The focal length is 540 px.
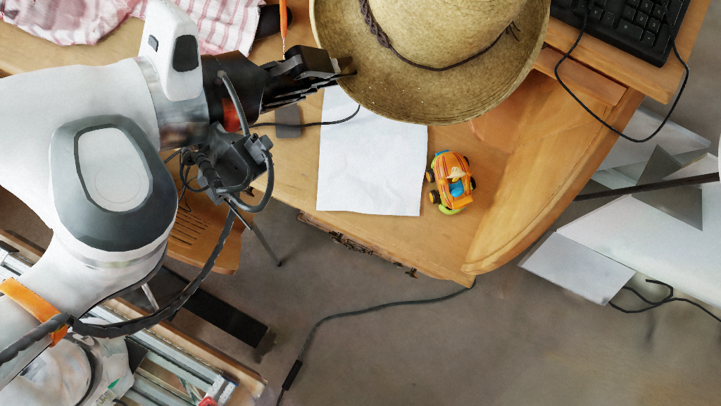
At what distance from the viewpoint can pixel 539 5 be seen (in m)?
0.636

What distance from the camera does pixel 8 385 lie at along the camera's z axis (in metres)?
0.620

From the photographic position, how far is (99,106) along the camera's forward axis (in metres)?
0.433

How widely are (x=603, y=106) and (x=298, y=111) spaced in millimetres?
557

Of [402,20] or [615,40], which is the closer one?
[402,20]

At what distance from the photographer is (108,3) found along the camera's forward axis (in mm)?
1007

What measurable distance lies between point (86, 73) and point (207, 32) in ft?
2.167

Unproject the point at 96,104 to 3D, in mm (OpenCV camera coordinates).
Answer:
(-212, -79, 432)

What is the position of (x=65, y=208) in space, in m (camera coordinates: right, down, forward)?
(-0.216, 0.004, 0.394)

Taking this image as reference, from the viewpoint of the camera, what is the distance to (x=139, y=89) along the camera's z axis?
452 mm

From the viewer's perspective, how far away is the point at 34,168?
1.326ft

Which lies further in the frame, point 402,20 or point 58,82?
point 402,20

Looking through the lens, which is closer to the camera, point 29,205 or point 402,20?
point 29,205

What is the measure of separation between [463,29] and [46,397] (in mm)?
637

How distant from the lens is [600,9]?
699mm

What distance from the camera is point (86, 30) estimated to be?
1.009 metres

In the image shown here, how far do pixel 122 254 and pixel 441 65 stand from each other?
1.219ft
